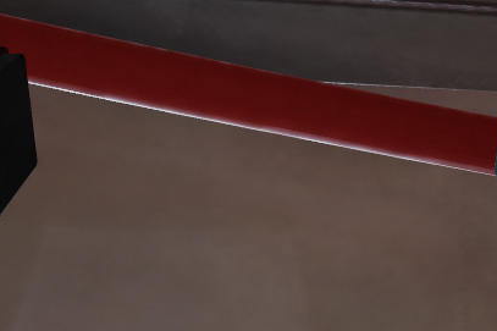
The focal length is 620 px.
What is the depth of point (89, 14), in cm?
23.0
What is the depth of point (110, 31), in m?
0.234
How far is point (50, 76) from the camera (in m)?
0.200
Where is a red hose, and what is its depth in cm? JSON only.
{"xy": [373, 122], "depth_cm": 20.6}
